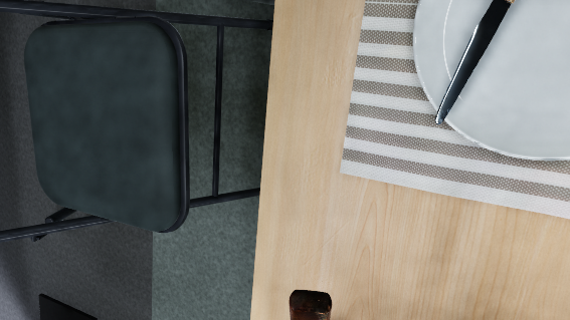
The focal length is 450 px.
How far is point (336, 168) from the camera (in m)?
0.46
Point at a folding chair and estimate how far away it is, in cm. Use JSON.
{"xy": [118, 71], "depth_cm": 76.7}
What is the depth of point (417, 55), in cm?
38.0
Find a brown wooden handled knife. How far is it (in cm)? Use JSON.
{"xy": [486, 26], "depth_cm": 34.8}
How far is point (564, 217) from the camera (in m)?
0.37
